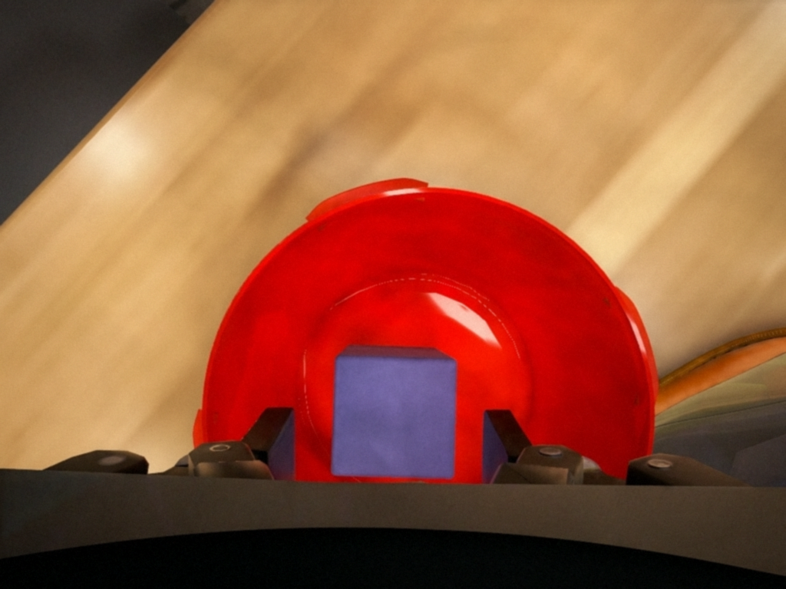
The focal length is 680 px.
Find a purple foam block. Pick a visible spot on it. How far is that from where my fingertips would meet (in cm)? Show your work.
Where the fingertips would meet: pixel (387, 445), depth ~ 17.5 cm
Purple foam block: pixel (388, 388), depth ~ 20.5 cm
Ahead = object depth - fingertip depth = 20.5 - 17.5 = 3.0 cm
Right of the fingertips ~ 0.0 cm
Down from the fingertips ~ -1.1 cm
Straight-line distance = sqrt(ahead**2 + right**2 + down**2) = sqrt(3.0**2 + 0.0**2 + (-1.1)**2) = 3.2 cm
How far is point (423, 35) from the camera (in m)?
0.290
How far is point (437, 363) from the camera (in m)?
0.206
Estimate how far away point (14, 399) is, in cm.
27.9
